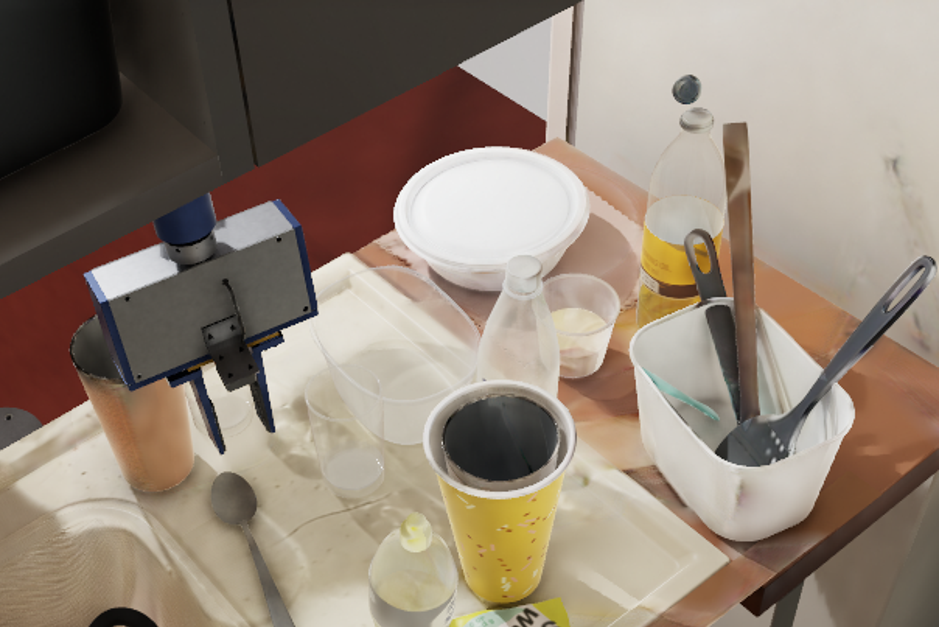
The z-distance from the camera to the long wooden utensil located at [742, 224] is 1176 millimeters.
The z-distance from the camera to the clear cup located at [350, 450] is 1182 millimeters.
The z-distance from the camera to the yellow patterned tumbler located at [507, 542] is 1063 millimeters.
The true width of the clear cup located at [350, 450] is 62 millimeters.
